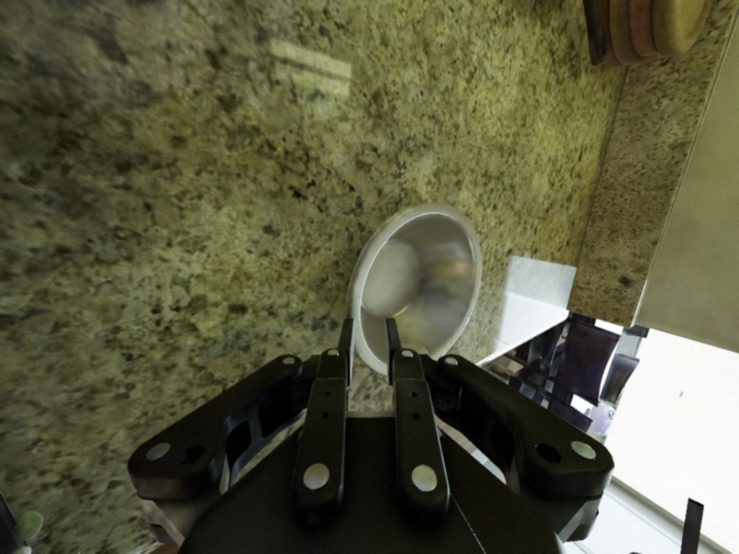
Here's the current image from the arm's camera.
Operator: distance from fingertips to point (200, 126)?
Robot: 15.2 cm
Operator: Horizontally speaking, is point (233, 0) right of the tool tip? Answer yes or no.
Robot: no
Operator: What is the separation between the fingertips and point (369, 368)?
Robot: 11.5 cm
Operator: Measured only along the gripper's pointing direction, how far away from the fingertips is point (233, 0)?
Robot: 2.6 cm
